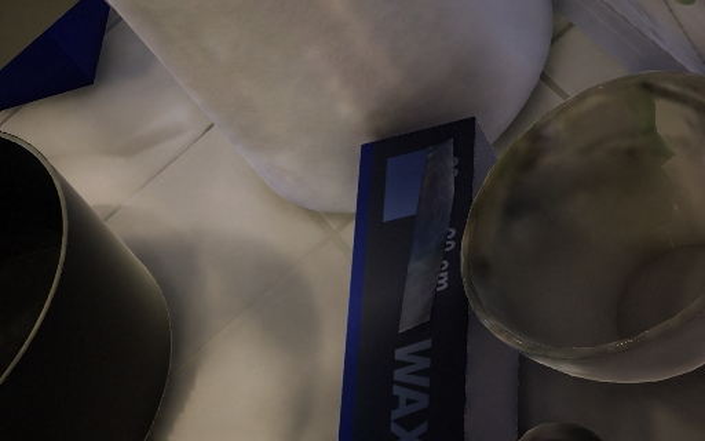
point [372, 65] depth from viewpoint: 1017 millimetres.
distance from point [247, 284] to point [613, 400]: 203 millimetres.
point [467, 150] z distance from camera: 1002 millimetres.
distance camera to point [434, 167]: 1003 millimetres.
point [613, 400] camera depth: 958 millimetres.
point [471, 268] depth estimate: 944 millimetres.
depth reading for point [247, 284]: 1096 millimetres.
